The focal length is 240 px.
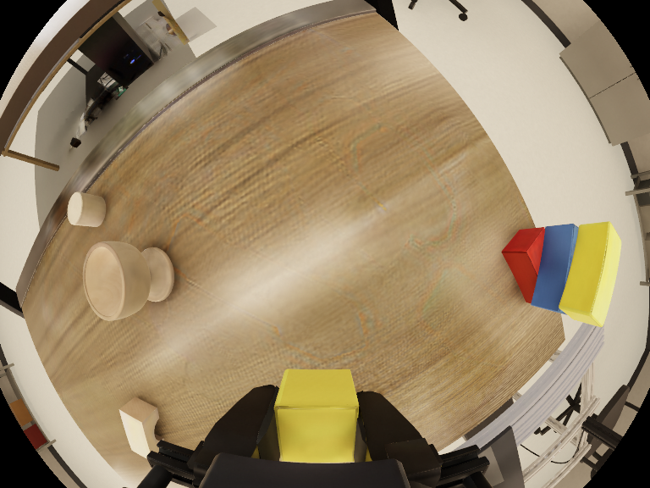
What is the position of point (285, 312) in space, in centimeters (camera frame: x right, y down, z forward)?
(-2.7, 4.6, 16.1)

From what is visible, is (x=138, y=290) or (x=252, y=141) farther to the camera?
(x=252, y=141)

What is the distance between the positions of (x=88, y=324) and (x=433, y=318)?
12.82 inches

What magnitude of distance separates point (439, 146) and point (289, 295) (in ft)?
0.51

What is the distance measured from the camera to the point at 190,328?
16.0 cm

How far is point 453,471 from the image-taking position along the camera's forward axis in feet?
0.13

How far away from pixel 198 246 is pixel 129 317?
0.328 ft

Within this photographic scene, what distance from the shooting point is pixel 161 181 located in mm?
162

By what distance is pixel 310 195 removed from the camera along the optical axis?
0.16 meters

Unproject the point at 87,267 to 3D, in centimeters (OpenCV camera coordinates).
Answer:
(-15.3, 1.5, 10.5)

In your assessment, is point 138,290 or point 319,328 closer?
point 138,290

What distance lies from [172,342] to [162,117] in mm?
192

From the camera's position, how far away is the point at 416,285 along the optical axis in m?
0.16

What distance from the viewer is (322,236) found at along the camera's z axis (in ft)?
0.53

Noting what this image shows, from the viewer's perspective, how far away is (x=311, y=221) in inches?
6.39

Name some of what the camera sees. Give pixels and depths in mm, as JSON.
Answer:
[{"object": "wooden cup", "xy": [123, 278], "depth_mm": 102}, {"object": "red rectangular block", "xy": [526, 250], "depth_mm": 134}, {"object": "yellow rectangular block", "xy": [586, 299], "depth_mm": 81}, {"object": "yellow cube", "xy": [301, 401], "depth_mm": 70}, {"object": "natural wood cylinder", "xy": [83, 203], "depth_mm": 131}, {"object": "blue rectangular block", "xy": [547, 279], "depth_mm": 121}]

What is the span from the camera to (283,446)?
6.7cm
